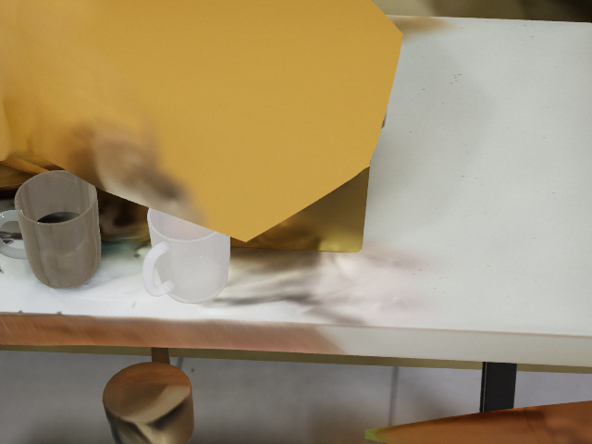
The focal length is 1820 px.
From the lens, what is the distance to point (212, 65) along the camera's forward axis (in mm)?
1618

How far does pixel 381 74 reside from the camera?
5.394ft

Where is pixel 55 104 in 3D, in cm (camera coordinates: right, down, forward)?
(-21.4, -10.5, 162.0)

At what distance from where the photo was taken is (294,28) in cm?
165.9

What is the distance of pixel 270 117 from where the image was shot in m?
1.608

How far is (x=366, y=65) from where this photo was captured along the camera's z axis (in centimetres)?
164.7

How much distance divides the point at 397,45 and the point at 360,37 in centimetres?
3.5

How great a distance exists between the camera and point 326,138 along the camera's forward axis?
1608 millimetres

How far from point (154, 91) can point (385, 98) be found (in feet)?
0.682

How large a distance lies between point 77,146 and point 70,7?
4.85 inches

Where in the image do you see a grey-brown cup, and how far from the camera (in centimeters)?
(53, 252), 163.5 centimeters

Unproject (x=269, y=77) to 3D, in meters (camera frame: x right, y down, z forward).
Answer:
(-0.024, -0.129, 1.624)

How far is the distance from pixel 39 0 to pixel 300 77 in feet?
0.793

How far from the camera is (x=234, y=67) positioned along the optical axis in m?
1.621

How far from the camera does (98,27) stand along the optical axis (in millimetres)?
1609
